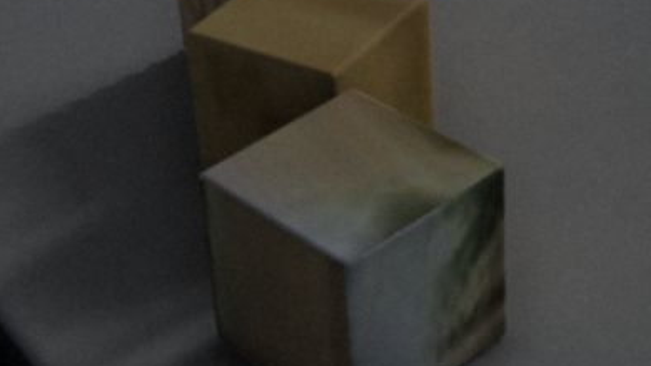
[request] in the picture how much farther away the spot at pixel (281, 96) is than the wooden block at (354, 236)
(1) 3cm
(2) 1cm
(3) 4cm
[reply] 3
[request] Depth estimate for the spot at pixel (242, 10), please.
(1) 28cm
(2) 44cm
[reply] 1
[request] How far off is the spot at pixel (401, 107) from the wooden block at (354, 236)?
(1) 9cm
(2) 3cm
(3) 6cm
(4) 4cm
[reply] 3
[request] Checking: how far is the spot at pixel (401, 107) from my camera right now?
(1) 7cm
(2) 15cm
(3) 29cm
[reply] 3
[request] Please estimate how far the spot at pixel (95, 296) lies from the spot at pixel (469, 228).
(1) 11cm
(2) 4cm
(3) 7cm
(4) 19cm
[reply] 3
